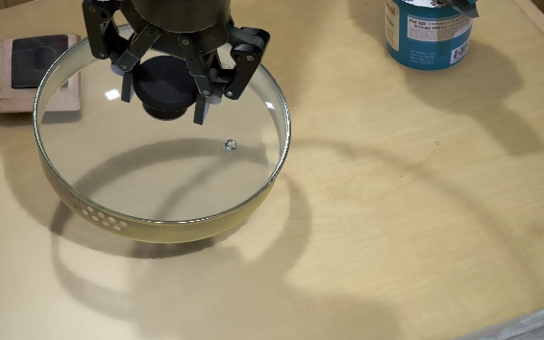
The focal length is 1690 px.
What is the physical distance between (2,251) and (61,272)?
0.055m

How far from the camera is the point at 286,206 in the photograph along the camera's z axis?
1.390 meters

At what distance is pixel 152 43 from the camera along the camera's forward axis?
125.7cm

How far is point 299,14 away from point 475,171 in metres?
0.259

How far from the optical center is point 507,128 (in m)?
1.456

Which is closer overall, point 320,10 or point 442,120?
point 442,120

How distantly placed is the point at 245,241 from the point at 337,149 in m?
0.133

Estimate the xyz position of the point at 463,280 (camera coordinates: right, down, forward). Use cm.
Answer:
(15.0, 8.7, 132.6)

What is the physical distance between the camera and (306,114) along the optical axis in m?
1.472

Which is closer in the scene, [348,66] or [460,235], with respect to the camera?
[460,235]

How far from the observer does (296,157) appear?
4.698 ft

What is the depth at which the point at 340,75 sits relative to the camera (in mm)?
1510

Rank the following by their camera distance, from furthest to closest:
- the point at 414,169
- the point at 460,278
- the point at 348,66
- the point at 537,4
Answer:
1. the point at 537,4
2. the point at 348,66
3. the point at 414,169
4. the point at 460,278

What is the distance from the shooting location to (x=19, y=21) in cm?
157.3

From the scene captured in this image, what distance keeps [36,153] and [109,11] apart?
0.230m

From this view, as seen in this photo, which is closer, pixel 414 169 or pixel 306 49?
pixel 414 169

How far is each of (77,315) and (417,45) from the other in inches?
15.86

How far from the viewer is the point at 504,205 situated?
1.387 meters

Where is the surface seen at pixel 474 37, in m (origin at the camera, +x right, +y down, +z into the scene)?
(0.185, -0.121, 1.547)

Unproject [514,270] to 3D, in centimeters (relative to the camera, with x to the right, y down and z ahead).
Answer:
(19.1, 7.9, 133.4)

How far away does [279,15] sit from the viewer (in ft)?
5.165

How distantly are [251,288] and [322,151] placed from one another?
169 millimetres

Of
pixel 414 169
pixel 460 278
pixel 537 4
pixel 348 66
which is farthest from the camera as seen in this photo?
pixel 537 4
